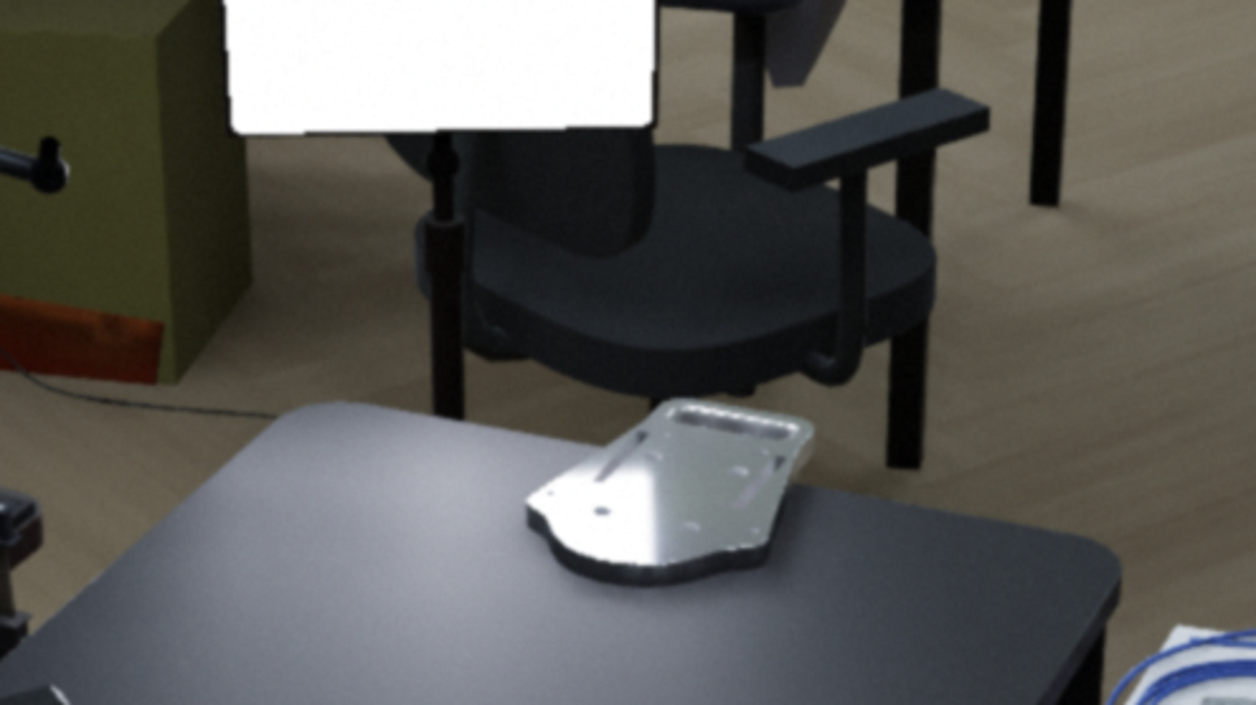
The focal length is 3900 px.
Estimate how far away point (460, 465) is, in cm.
301.8
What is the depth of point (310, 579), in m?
2.85
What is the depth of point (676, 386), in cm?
386.1
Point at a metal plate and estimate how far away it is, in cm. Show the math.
Location: (696, 493)
Edge pixels: (560, 476), (783, 513)
Size in the image = sqrt((783 - 560)^2 + (513 - 476)^2) = 226 px
Real size ≈ 17.5 cm
Depth = focal length * real size / size in the image = 3900 * 17.5 / 226 = 302.0 cm
